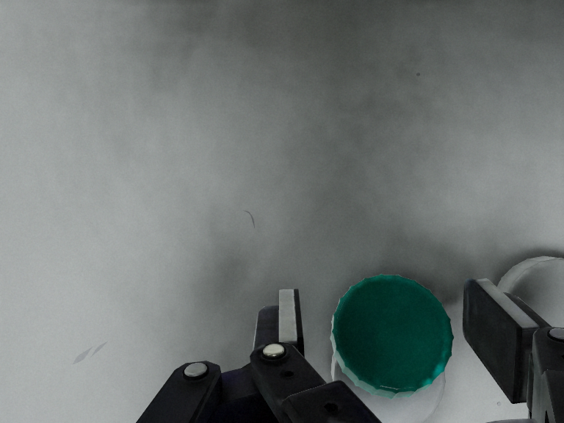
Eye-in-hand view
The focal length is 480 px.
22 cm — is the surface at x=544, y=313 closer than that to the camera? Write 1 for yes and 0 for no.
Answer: 1
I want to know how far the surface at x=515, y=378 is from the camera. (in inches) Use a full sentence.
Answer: From where the picture was taken, the surface at x=515, y=378 is about 4.9 in away.
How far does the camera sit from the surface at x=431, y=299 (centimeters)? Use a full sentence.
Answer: Seen from the camera, the surface at x=431, y=299 lies at a depth of 16.6 cm.
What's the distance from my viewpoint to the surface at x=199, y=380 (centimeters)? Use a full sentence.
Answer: The surface at x=199, y=380 lies at roughly 10.7 cm from the camera.
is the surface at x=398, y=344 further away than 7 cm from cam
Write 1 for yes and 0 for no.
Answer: 1
